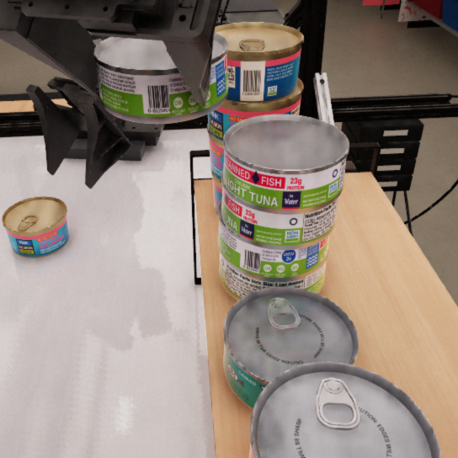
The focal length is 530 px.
16 cm of clearance, enough for the can @ (45,244)?
Answer: yes
